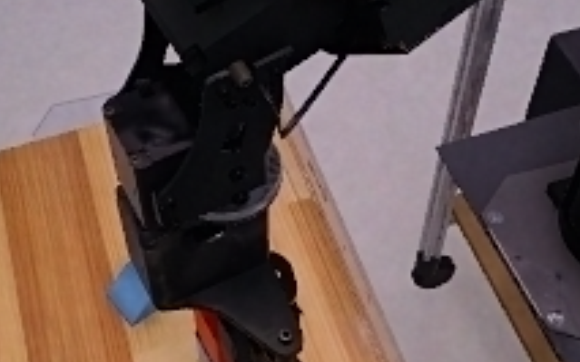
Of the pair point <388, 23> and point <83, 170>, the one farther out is point <83, 170>.
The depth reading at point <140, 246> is 30.4 cm.
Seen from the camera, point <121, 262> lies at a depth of 57.8 cm.
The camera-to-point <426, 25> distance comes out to 25.1 cm.
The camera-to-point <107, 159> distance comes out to 62.7 cm.
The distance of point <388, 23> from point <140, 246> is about 11.5 cm.
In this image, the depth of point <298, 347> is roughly 32.3 cm.
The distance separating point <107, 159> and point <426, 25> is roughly 41.0 cm.
